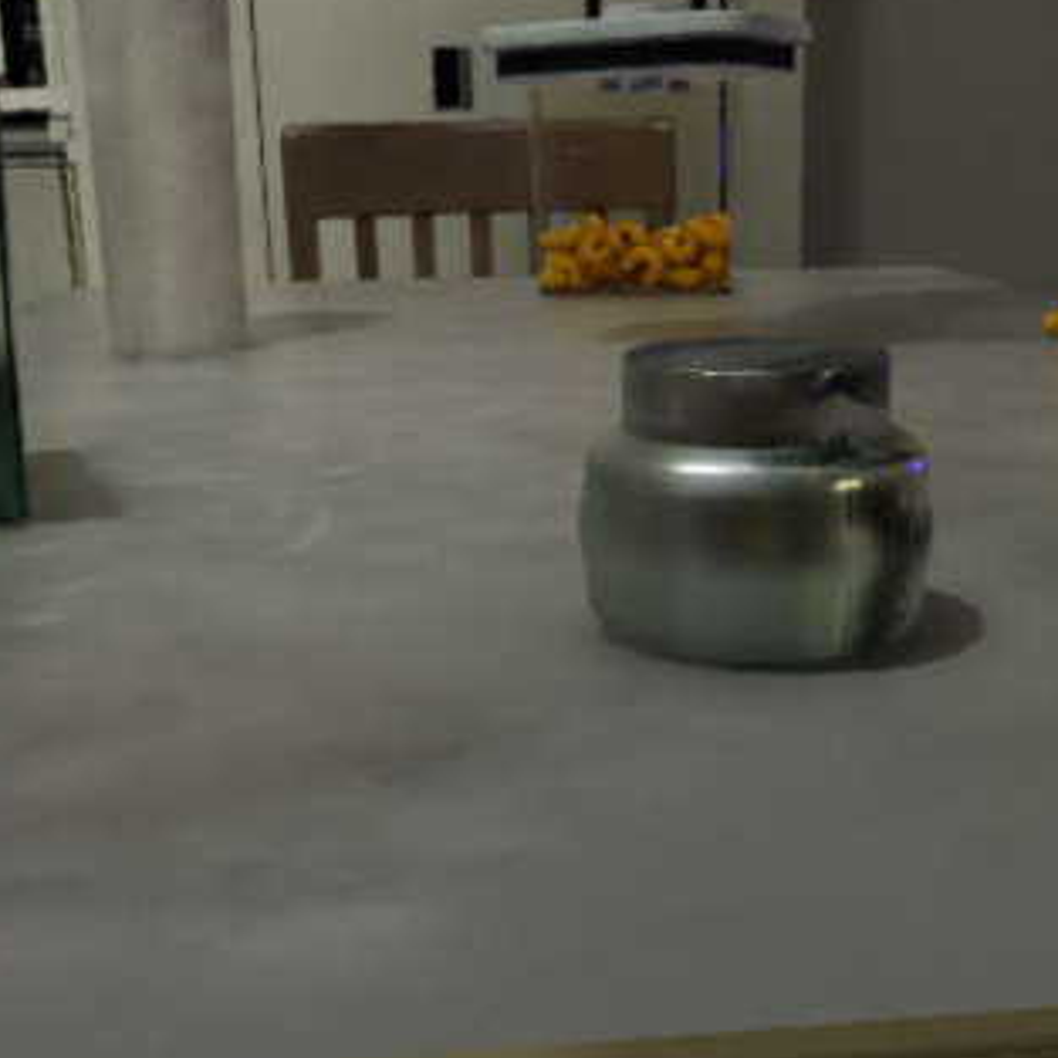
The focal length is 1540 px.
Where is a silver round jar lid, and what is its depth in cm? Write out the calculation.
Location: (691, 387)
Endpoints: (621, 385), (891, 385)
Size in the image = 891 - 621 = 270 px
True size ≈ 5.9 cm
Distance from the camera = focal length * true size / size in the image = 1540 * 5.9 / 270 = 33.7 cm
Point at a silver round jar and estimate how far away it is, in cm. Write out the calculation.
Location: (664, 545)
Endpoints: (578, 536), (932, 540)
Size in the image = sqrt((932 - 578)^2 + (540 - 536)^2) = 354 px
True size ≈ 7.8 cm
Distance from the camera = focal length * true size / size in the image = 1540 * 7.8 / 354 = 33.9 cm
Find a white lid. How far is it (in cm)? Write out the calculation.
Location: (711, 45)
Endpoints: (479, 49), (794, 49)
Size in the image = 794 - 479 = 315 px
True size ≈ 16.2 cm
Distance from the camera = focal length * true size / size in the image = 1540 * 16.2 / 315 = 79.2 cm
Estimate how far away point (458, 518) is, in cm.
46.9
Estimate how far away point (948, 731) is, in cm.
29.4
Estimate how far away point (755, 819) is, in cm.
25.7
